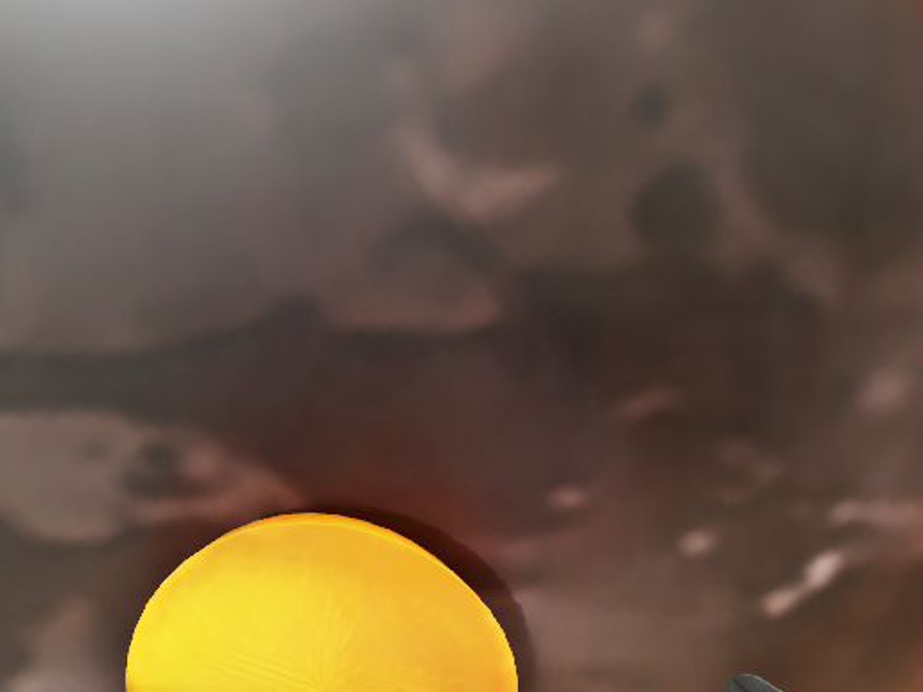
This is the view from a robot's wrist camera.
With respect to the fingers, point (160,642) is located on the left.
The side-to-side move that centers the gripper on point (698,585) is 3.8 cm to the right.
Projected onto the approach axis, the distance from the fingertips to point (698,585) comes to 1.9 cm.
